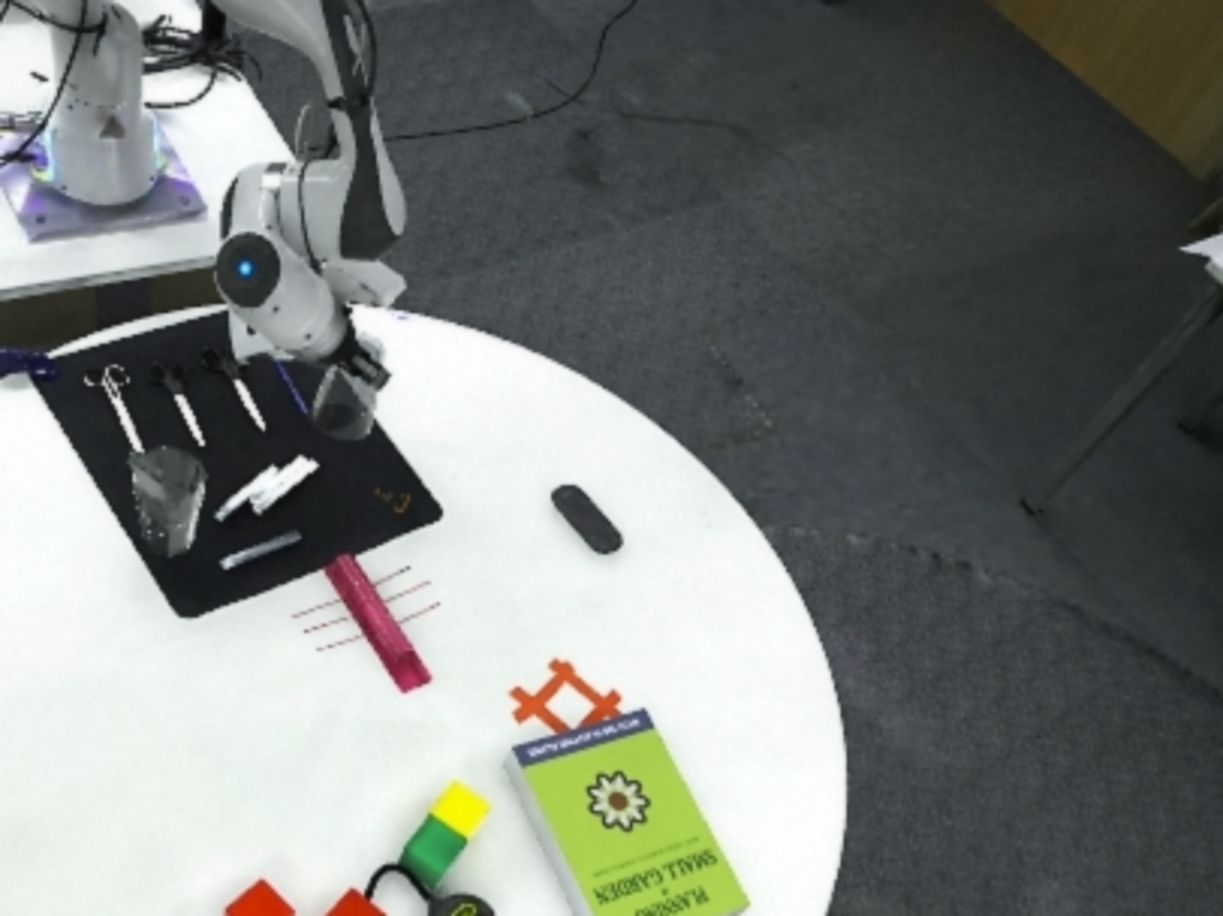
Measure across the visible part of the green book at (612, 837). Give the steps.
Real size ~ 18.4 cm
Endpoints: (551, 867), (695, 798)
Size in pixels = sqrt((695 - 551)**2 + (867 - 798)**2) = 160 px
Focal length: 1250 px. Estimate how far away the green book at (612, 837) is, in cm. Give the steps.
Distance from the camera = focal length * real size / size in pixels = 1250 * 18.4 / 160 = 143.8 cm
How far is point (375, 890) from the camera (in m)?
1.311
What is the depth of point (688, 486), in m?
1.741
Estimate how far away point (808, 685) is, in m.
1.596
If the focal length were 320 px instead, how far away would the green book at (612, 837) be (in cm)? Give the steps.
Distance from the camera = focal length * real size / size in pixels = 320 * 18.4 / 160 = 36.8 cm
